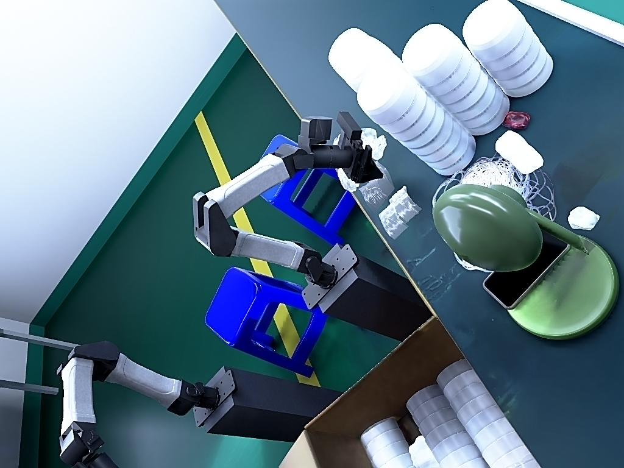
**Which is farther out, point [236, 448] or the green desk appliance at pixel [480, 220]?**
point [236, 448]

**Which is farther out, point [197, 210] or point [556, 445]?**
point [197, 210]

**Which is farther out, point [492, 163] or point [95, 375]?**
point [95, 375]

